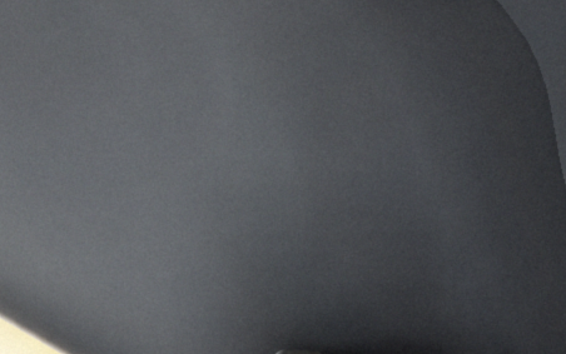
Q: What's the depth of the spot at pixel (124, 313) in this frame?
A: 4 in.
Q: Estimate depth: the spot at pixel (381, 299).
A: 4 in.
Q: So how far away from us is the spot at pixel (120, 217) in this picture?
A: 4 in.
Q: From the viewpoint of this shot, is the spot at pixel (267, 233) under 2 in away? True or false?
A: False.
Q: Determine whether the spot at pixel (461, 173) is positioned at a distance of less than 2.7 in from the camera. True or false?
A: False.
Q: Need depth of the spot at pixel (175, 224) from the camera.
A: 4 in.
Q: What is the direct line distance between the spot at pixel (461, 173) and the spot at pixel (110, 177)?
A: 3 in.
